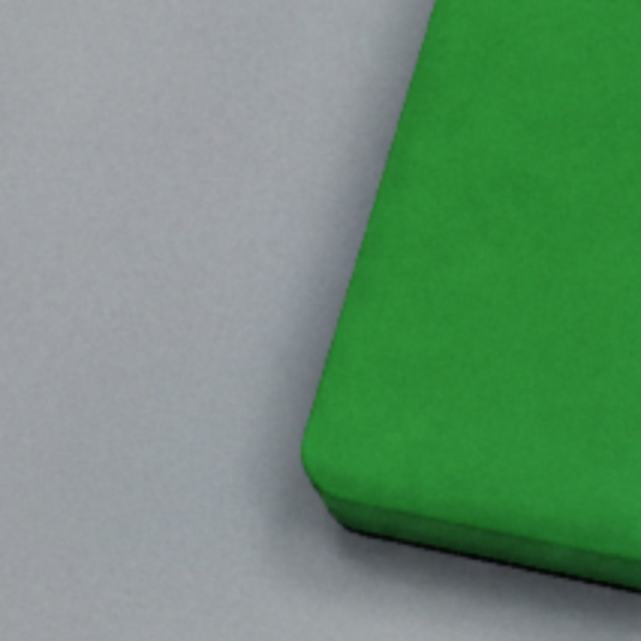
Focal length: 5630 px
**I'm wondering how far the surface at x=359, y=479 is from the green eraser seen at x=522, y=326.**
Roughly 3.2 centimeters.

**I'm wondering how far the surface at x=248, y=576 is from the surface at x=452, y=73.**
Roughly 7.6 centimeters.

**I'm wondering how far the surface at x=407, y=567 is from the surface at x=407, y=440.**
Roughly 2.1 centimeters.

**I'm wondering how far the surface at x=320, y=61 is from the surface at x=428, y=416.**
Roughly 7.0 centimeters.

